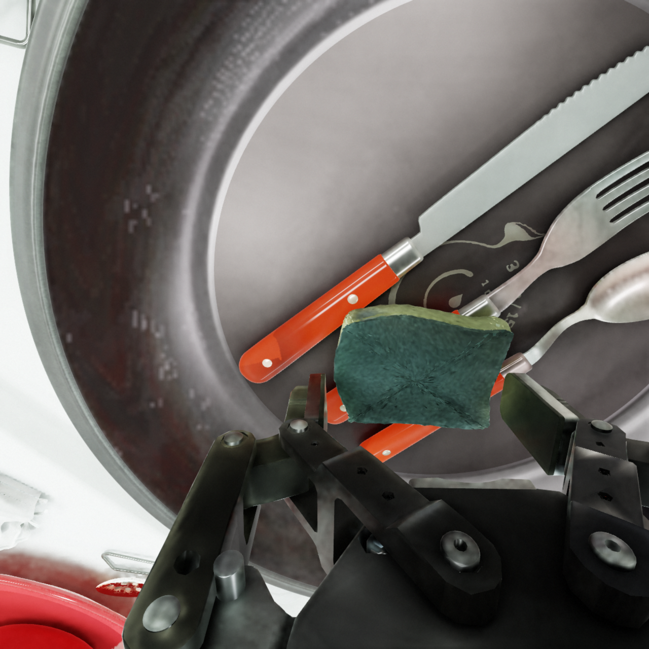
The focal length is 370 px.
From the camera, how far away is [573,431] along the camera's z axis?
0.388 feet

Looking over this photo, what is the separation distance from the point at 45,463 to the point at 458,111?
0.254 metres

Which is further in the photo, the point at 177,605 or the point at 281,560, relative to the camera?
the point at 281,560

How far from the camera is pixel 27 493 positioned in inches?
9.40

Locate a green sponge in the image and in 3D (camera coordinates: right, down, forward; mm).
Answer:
[396, 341], at (29, 7, 147)

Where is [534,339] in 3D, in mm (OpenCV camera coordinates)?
(101, 7, 177)

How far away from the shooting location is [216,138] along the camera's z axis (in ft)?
0.449

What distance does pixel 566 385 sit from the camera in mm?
190

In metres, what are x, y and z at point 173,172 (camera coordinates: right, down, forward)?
(-0.055, -0.056, 0.136)

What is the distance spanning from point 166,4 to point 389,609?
0.146 metres

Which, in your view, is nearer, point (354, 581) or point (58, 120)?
point (354, 581)

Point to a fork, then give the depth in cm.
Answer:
(580,222), 14.7 cm

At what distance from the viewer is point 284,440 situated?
10.7 cm

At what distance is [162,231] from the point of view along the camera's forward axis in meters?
0.146

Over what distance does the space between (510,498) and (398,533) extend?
0.035 metres

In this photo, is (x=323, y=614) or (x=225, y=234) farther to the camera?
(x=225, y=234)

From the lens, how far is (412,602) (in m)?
0.064

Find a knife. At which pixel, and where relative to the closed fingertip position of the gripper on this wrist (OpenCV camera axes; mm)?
(537, 155), offset (40, -89, -29)

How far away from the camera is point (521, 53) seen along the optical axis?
0.416 feet

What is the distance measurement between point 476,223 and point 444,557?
0.128 metres
